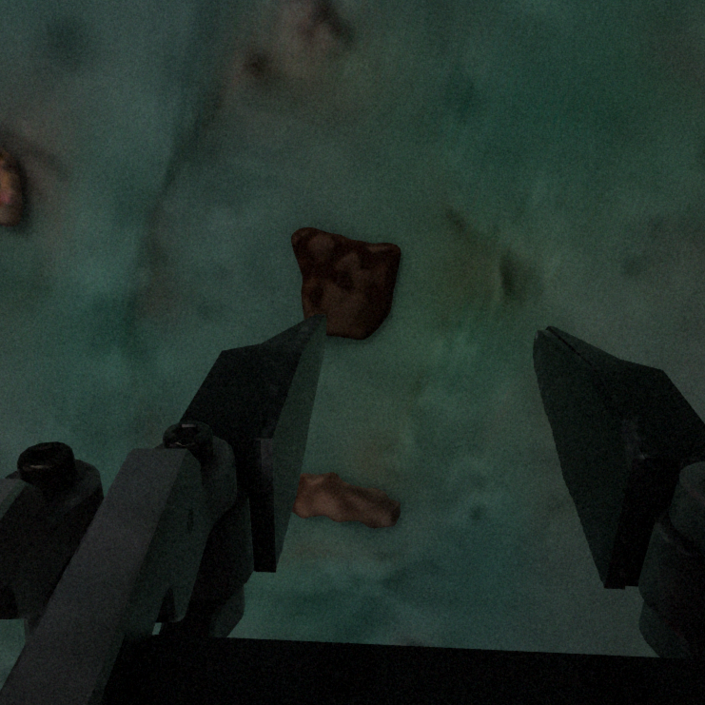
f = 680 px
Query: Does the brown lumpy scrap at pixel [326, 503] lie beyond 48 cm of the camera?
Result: no
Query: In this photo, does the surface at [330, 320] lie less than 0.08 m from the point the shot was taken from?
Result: no
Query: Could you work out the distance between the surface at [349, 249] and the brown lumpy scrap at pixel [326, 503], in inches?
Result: 3.0 in
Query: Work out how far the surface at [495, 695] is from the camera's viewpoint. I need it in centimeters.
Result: It's roughly 4.5 cm from the lens.
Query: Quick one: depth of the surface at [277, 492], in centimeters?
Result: Maybe 8.7 cm.
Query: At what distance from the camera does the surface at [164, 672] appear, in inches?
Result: It's 1.9 in away.
